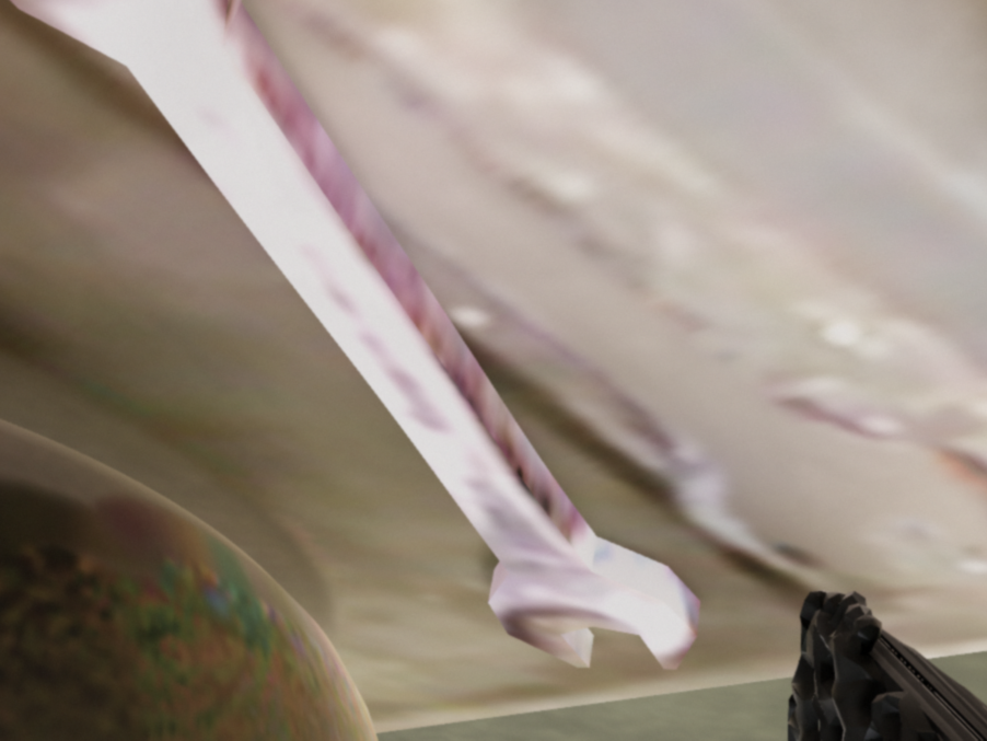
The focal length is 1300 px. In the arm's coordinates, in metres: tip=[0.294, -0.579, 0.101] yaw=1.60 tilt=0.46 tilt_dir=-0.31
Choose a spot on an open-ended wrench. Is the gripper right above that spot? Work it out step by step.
Open-ended wrench: at (126, 6)
Going straight down, the gripper lands at: (474, 130)
Gap right in the image: about -0.032 m
Gap up in the image: about 0.015 m
Image right, in the arm's axes = (cos(yaw), sin(yaw)) = (cos(1.60), sin(1.60)) = (-0.029, 1.000)
Image up, in the arm's axes = (-sin(yaw), cos(yaw)) = (-1.000, -0.029)
Move = gap right * image right + gap up * image up = -0.032 * (-0.029, 1.000) + 0.015 * (-1.000, -0.029) = (-0.014, -0.032) m
Target = tip + move = (0.294, -0.579) + (-0.014, -0.032) = (0.280, -0.611) m
Distance to move = sqrt((-0.014)^2 + (-0.032)^2) = 0.035 m
Lined up (within 0.02 m)? 0.035 >= 0.02, so no
